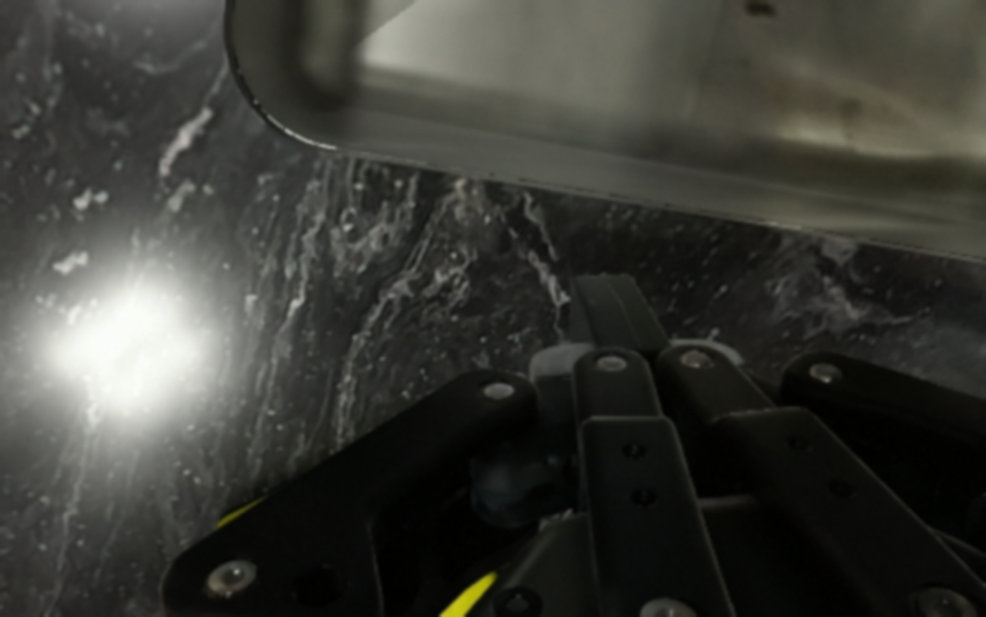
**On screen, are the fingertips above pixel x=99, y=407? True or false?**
True.

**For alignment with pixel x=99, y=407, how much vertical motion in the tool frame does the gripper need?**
Down: 0.046 m.

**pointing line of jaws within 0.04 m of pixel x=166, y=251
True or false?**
False.

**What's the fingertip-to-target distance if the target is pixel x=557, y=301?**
0.067 m.

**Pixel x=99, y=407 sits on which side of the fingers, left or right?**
Left.

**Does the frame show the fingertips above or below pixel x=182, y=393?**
Above.

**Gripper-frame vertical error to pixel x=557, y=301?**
Down: 0.024 m.

